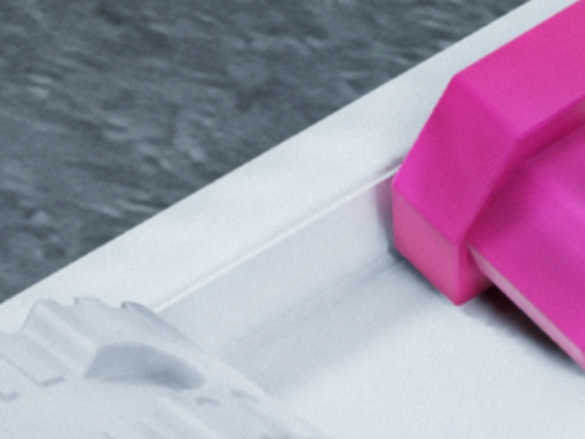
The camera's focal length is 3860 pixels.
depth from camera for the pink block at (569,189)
0.74 metres
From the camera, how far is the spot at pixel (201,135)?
1.93 metres
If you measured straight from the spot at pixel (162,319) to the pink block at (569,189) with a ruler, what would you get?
0.08 metres
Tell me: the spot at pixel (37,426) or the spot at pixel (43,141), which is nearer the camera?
the spot at pixel (37,426)
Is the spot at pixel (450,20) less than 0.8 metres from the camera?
no
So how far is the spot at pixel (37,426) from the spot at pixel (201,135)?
1.26 metres
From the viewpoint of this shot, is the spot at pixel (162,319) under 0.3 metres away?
no
